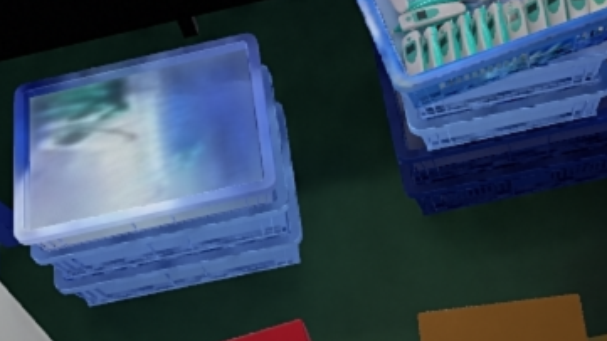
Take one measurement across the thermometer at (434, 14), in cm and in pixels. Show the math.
Physical size ≈ 14.0 cm
Endpoints: (397, 25), (465, 6)
Size in the image = √((465 − 397)² + (25 − 6)²) = 71 px
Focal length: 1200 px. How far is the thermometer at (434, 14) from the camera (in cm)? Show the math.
Depth = focal length × physical size / size in the image = 1200 × 14.0 / 71 = 236.6 cm
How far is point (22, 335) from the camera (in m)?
1.835
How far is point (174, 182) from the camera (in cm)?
253.8
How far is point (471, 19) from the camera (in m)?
2.353
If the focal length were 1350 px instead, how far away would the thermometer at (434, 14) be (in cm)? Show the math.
Depth = focal length × physical size / size in the image = 1350 × 14.0 / 71 = 266.2 cm
